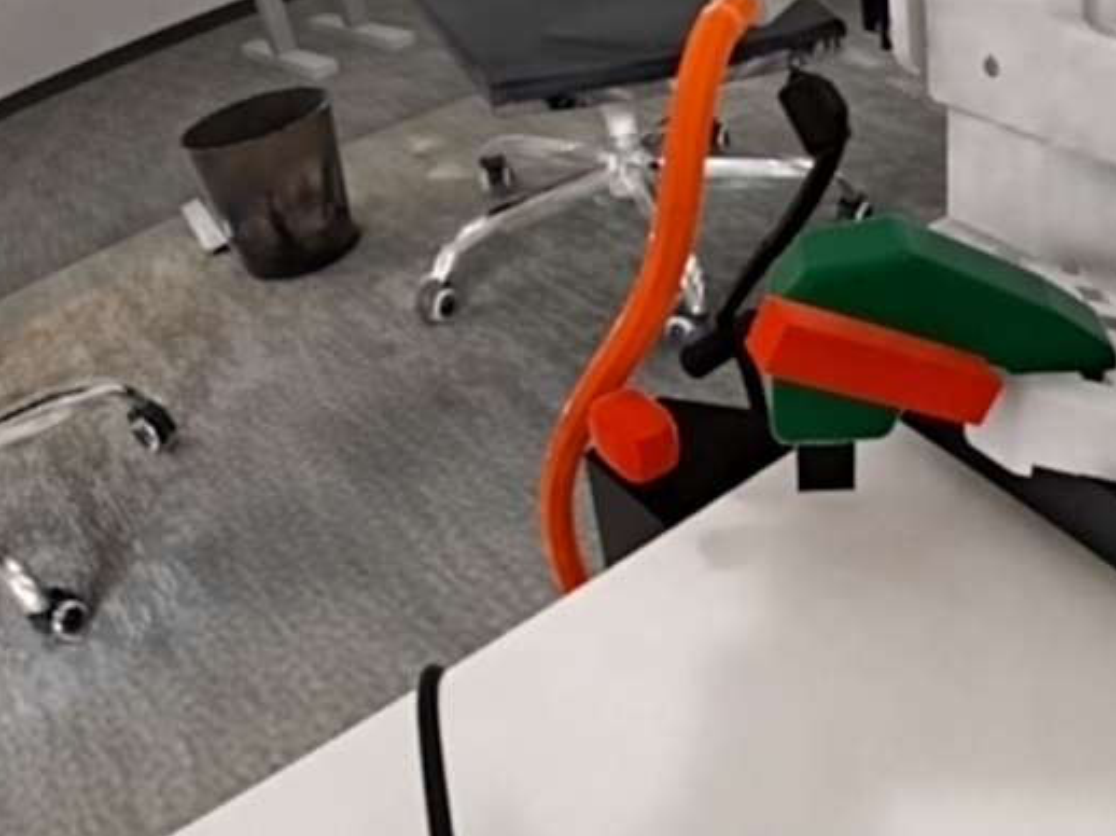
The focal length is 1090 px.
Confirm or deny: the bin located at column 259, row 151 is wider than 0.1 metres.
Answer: Yes
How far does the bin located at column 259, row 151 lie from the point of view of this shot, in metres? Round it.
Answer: 1.8
